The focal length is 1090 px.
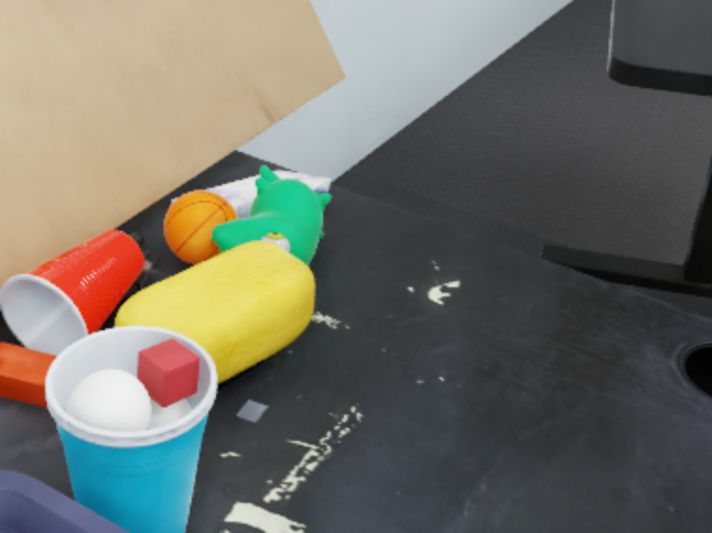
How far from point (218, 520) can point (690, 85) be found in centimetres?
51.4

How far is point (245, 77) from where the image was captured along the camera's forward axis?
1.049 m

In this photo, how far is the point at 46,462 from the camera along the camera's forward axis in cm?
71.9

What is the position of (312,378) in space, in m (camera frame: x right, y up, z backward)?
(-0.032, -0.083, -0.810)

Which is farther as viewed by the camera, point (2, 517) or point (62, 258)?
point (62, 258)

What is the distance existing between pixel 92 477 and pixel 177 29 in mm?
517

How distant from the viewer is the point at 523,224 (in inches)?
96.79

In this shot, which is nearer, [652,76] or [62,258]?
[62,258]

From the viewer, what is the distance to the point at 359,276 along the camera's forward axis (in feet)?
3.040

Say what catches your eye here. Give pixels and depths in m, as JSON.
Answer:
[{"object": "teal cup", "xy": [134, 490], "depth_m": 0.598}, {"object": "orange block", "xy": [23, 374], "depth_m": 0.760}, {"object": "red block", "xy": [175, 383], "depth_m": 0.613}, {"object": "red party cup", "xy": [62, 318], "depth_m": 0.828}]

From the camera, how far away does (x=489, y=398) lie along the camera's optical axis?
2.639ft

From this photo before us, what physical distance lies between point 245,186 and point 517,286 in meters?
0.258

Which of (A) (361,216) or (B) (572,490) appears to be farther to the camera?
(A) (361,216)

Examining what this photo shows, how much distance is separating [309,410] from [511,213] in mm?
1775

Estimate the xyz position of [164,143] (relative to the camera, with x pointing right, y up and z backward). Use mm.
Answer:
(-167, 108, -951)

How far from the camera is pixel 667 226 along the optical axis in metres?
2.495

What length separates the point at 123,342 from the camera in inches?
25.23

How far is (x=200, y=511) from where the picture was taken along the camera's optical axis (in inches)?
27.27
